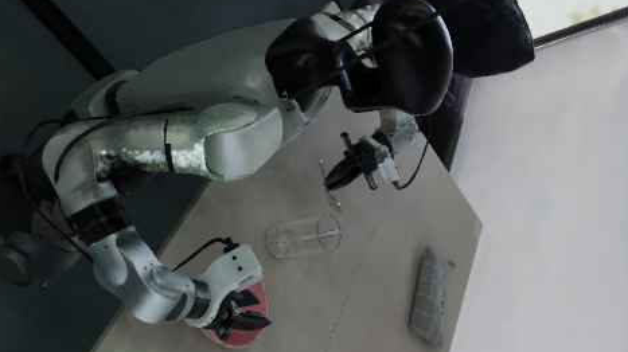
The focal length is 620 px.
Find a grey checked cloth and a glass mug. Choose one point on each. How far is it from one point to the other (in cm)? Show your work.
Grey checked cloth: pixel (435, 274), depth ≈ 149.1 cm
Glass mug: pixel (323, 237), depth ≈ 114.0 cm
Gap across the image ≈ 29.4 cm
Depth gap = 149.1 − 114.0 = 35.1 cm
Straight-line distance = √(gap across the image² + depth gap²) = √(29.4² + 35.1²) = 45.8 cm
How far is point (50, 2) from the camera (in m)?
1.63
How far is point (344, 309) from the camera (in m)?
1.28
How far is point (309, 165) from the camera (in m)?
1.28
